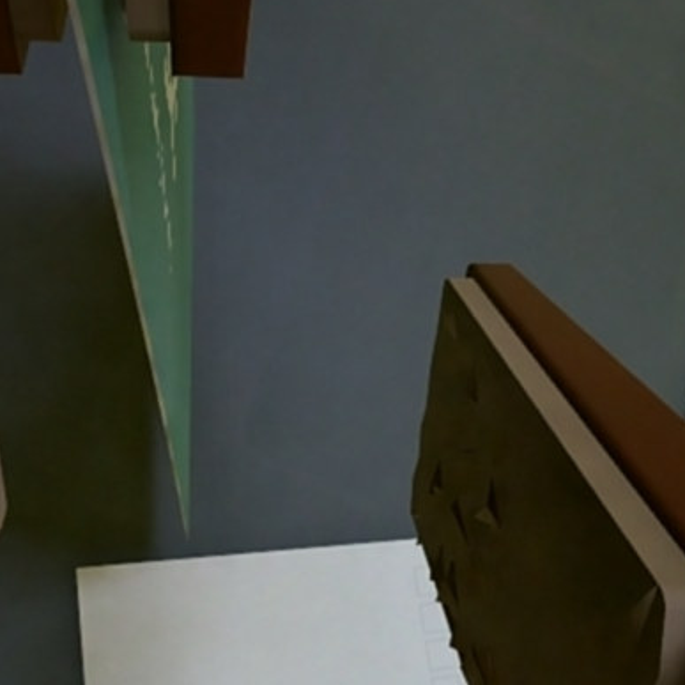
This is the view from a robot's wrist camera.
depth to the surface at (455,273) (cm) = 22.8
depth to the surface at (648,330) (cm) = 24.7
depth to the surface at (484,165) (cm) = 24.5
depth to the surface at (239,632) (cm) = 17.0
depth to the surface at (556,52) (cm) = 27.1
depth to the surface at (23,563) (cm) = 16.0
